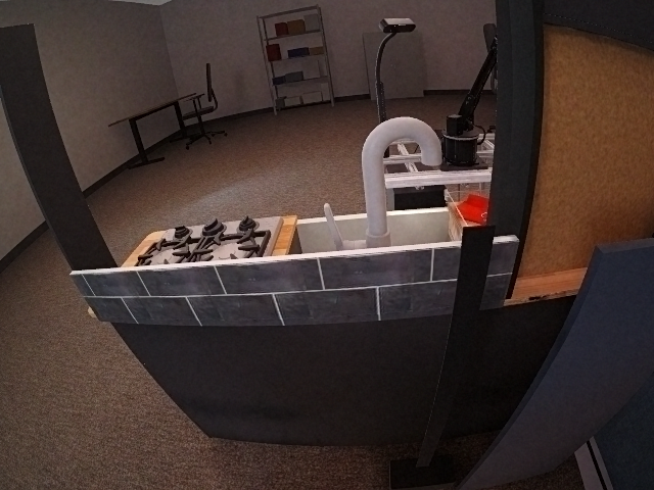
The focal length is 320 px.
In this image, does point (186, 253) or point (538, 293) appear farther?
point (186, 253)

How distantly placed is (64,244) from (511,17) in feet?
2.216

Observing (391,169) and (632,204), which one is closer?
(632,204)

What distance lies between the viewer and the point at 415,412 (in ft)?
1.936

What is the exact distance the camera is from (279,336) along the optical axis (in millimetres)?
468

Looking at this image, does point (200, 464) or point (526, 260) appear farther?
point (200, 464)

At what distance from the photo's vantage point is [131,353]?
3.530 feet

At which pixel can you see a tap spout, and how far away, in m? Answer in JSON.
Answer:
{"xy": [375, 181], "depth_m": 0.381}

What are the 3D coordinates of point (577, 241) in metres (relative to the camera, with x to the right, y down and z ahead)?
(0.366, -0.005, 0.371)

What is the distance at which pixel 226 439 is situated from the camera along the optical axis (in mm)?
768

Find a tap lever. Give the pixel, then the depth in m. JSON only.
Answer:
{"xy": [333, 226], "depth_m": 0.428}

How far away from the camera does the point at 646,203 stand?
0.320 meters

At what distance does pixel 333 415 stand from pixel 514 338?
392 mm

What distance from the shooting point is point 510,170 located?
32.5 centimetres

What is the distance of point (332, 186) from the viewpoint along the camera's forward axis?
2130mm

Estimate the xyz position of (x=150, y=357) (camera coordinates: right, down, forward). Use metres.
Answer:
(-0.351, 0.225, 0.548)

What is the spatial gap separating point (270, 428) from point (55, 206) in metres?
0.648

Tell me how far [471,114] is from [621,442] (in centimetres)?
91.2

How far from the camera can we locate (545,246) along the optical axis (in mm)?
379
